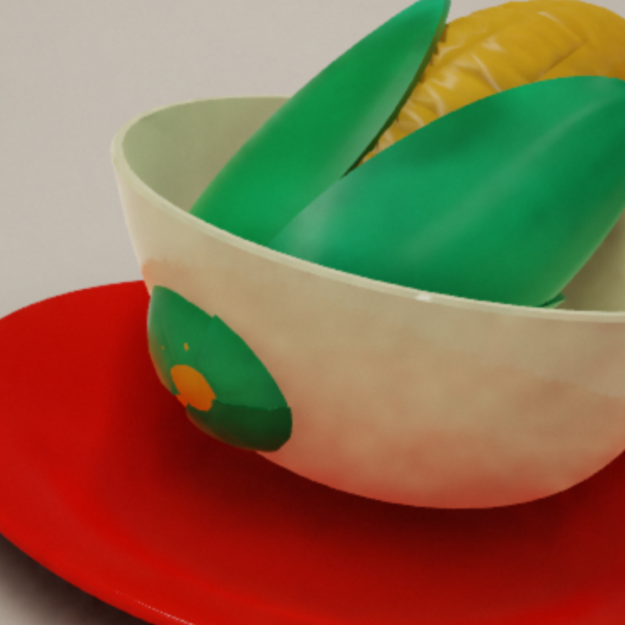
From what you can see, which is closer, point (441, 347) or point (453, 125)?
point (441, 347)

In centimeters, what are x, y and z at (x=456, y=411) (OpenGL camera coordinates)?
(1.5, -1.1, -19.4)

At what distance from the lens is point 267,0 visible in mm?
482

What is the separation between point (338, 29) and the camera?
18.36 inches

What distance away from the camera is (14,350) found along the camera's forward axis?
0.768 feet

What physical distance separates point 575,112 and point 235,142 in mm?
52

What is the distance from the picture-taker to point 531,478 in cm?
20.6

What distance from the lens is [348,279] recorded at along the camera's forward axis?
0.607 ft

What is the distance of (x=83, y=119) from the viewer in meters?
0.359

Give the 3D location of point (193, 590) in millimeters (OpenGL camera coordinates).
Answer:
(-13, -29, -191)

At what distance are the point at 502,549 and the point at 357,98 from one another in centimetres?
5.8

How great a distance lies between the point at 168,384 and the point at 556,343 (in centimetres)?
4.7

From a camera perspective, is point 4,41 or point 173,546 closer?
point 173,546

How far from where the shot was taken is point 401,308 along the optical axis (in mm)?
185

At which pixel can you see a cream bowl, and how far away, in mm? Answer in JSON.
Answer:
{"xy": [622, 340], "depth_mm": 190}

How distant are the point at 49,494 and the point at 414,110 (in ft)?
0.201

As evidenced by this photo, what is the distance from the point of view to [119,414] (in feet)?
0.775

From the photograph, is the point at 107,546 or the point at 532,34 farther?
the point at 532,34
